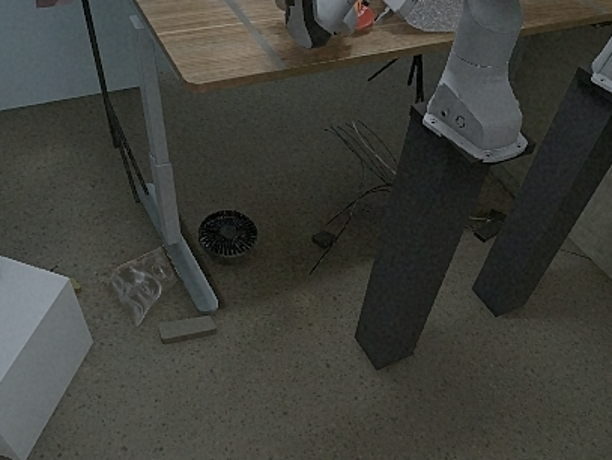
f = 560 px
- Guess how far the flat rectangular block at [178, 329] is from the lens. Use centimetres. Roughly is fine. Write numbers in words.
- one hundred seventy-five centimetres
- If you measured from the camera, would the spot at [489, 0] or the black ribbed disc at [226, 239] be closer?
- the spot at [489, 0]
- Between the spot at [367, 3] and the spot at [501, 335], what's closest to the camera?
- the spot at [367, 3]
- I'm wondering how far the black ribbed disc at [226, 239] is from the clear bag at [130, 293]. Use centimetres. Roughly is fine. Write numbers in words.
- thirty-seven centimetres
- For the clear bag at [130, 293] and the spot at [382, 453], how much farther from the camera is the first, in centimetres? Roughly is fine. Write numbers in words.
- thirty-one centimetres
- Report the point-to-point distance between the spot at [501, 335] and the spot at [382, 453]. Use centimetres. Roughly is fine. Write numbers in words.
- sixty-two centimetres
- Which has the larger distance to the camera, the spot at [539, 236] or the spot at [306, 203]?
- the spot at [306, 203]
